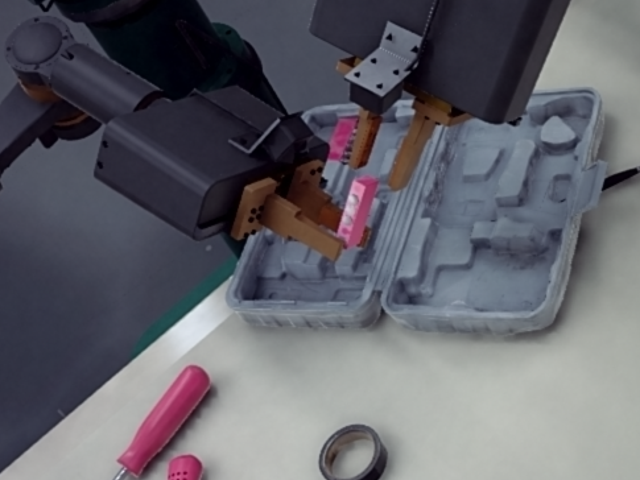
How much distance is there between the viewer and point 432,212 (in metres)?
0.92

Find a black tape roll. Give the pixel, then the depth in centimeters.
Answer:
(363, 479), 79.8 centimeters

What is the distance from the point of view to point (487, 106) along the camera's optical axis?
73.1 centimetres

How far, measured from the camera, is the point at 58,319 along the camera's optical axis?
218.9 centimetres

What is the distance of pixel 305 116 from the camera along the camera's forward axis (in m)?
1.02

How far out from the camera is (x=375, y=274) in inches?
34.75

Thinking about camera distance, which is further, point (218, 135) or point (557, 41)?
point (557, 41)

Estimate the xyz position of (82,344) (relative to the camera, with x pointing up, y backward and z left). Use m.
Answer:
(-0.174, -2.125, 0.394)

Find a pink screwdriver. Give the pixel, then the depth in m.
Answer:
[162, 427], 0.883 m

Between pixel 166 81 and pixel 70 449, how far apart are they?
1.338ft

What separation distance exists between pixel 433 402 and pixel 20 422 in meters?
1.37

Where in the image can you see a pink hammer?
(181, 474)

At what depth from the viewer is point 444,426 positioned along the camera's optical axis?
2.663 feet

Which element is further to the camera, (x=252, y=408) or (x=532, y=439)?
(x=252, y=408)

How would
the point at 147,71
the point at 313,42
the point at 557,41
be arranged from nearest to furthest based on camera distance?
the point at 557,41, the point at 147,71, the point at 313,42

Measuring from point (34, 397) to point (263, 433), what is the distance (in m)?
1.30

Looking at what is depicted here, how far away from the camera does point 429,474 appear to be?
79.4 centimetres

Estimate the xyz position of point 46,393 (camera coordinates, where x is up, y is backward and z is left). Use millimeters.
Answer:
(-250, -2086, 444)

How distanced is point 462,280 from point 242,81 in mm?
436

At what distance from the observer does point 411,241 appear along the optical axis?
2.930 ft
